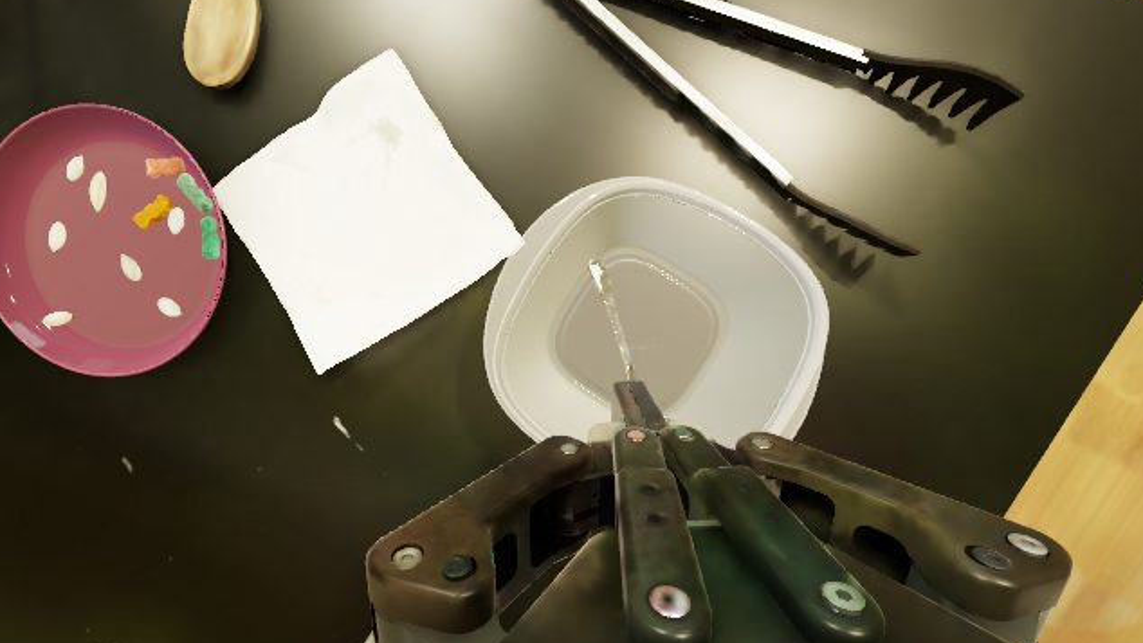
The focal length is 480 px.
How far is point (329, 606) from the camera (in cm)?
37.1
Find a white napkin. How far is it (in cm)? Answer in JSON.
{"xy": [383, 226], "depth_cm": 33.9}
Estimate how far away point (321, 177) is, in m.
0.339
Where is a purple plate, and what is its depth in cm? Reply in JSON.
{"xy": [8, 258], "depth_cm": 35.1}
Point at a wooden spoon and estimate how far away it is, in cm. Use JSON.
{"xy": [235, 18], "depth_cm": 32.6}
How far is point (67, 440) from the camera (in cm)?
37.1
